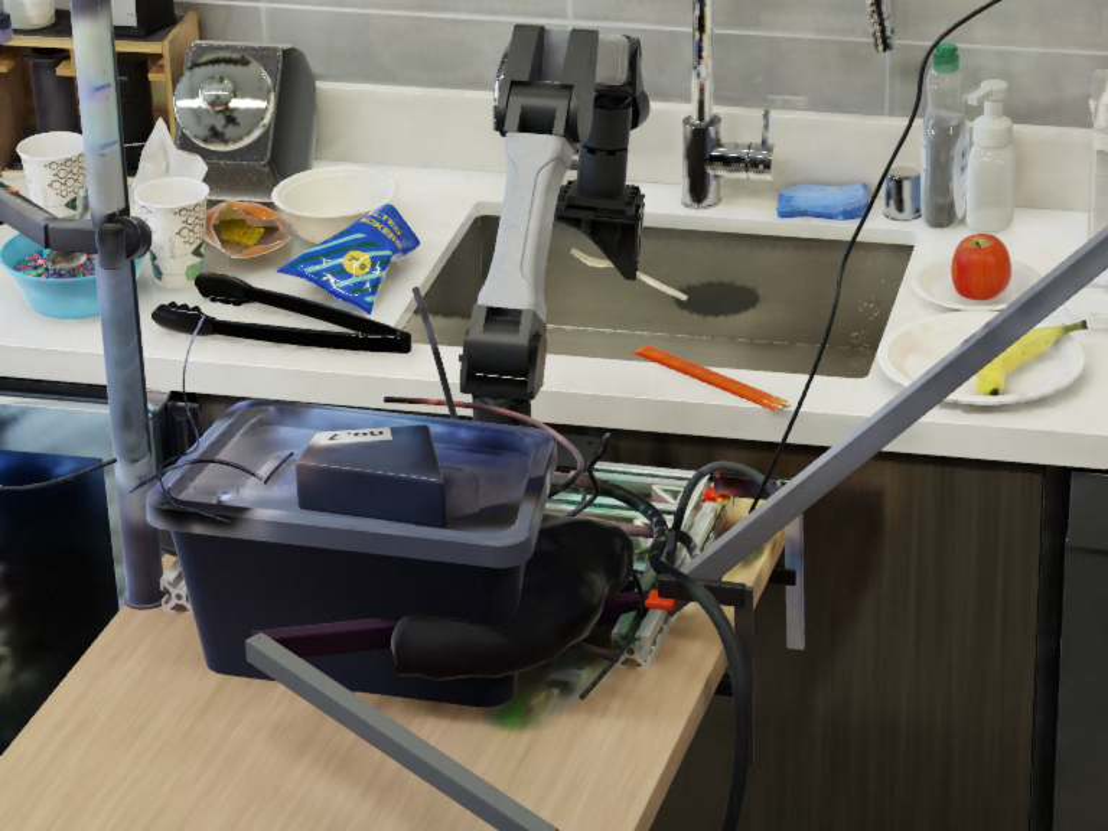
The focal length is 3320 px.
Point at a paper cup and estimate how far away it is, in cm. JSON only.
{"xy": [170, 230], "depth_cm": 390.3}
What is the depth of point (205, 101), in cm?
404.9
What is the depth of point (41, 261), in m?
3.941
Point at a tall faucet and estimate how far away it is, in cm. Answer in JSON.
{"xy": [743, 163], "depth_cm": 406.8}
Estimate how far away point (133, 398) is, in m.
3.233
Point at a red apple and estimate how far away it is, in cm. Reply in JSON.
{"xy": [987, 271], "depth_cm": 381.2}
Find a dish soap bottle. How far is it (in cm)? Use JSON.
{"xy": [947, 93], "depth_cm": 395.8}
